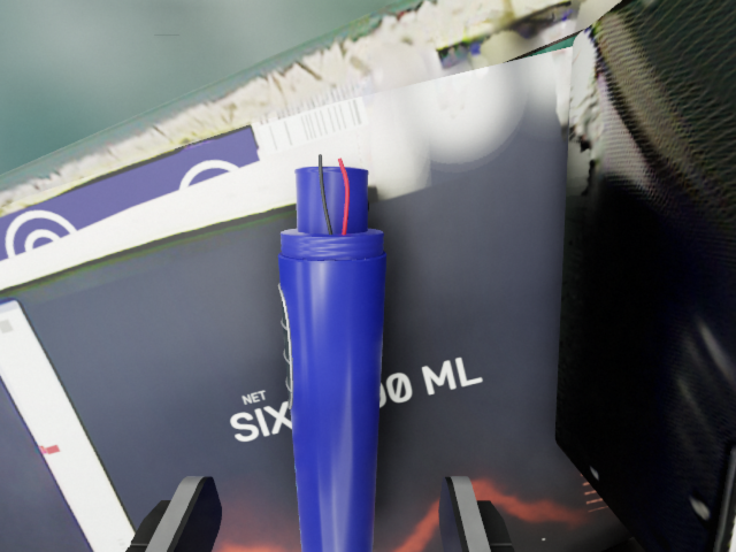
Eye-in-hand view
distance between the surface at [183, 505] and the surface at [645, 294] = 0.144 meters.
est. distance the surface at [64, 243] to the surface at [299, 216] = 0.110 meters.
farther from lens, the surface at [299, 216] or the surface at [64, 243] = The surface at [64, 243].
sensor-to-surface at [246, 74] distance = 0.140 meters.
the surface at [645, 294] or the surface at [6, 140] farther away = The surface at [6, 140].
